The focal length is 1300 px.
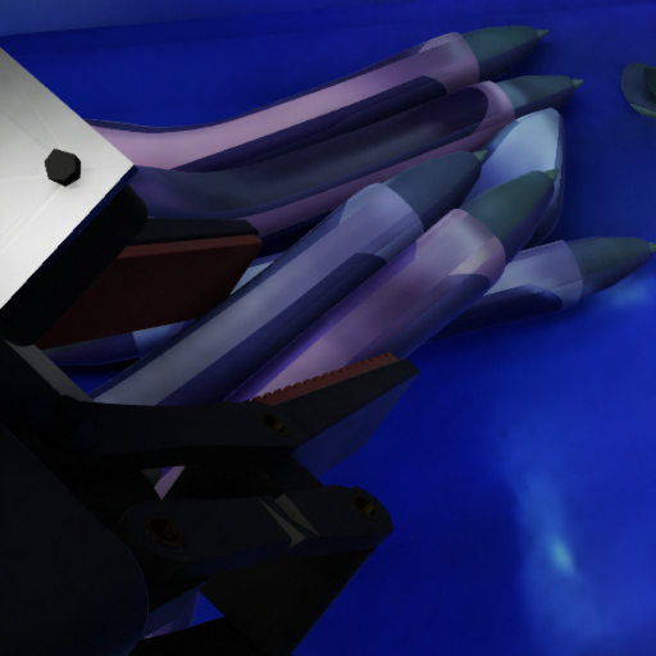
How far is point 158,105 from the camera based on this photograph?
42.1cm

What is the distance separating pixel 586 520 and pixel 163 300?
0.16m

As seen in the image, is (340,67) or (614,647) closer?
(614,647)

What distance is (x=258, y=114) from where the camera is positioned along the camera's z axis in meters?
0.40

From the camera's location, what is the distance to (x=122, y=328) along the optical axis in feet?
0.86

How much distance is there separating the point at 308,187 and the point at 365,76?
0.05 m

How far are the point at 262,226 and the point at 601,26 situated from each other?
0.476ft

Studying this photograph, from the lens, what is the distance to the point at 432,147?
0.40 m

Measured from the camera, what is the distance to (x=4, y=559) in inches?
5.26

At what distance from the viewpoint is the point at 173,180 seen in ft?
1.22

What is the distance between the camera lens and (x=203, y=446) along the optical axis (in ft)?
0.61

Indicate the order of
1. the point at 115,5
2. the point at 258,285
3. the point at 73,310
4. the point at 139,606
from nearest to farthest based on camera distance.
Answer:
the point at 139,606 → the point at 73,310 → the point at 258,285 → the point at 115,5

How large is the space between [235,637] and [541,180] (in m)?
0.15

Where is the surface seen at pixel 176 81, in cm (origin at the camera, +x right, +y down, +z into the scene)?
(-5.0, -8.0, 42.5)

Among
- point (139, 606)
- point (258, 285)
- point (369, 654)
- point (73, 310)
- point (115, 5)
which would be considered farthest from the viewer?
point (115, 5)

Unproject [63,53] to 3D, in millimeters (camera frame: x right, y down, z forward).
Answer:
(-87, -90, 428)

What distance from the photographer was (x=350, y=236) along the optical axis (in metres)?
0.30

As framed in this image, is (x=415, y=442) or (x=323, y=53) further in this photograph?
(x=323, y=53)

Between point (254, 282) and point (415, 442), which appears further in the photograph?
point (415, 442)

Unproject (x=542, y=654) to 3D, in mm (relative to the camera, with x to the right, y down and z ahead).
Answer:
(58, 89, 355)

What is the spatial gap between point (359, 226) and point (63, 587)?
0.567ft

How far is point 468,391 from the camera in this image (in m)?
0.39

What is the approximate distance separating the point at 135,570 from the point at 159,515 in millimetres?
18
